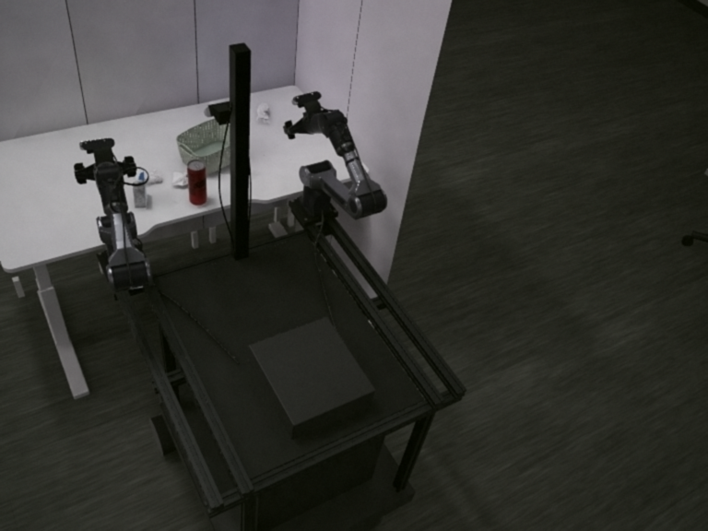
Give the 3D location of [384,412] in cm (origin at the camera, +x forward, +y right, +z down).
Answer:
(170.7, 7.9, 37.4)

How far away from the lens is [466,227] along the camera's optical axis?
336.0 cm

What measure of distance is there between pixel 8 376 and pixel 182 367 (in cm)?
114.6

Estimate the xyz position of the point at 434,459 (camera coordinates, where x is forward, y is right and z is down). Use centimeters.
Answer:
(245.0, 29.5, 70.9)

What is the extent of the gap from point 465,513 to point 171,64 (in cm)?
187.0

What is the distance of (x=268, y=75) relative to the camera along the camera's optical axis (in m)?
2.603

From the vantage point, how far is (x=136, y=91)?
2.355 meters

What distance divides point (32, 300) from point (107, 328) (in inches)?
13.51

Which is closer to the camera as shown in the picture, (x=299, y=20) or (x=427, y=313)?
(x=299, y=20)

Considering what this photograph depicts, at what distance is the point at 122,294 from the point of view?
183.7cm

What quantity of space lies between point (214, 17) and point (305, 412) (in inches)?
57.04

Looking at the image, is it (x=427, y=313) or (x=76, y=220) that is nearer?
(x=76, y=220)

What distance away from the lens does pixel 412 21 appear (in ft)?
6.237

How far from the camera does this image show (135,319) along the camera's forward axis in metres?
1.785

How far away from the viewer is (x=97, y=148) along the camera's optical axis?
1.702 metres

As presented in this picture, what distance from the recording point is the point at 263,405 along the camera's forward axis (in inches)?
66.03
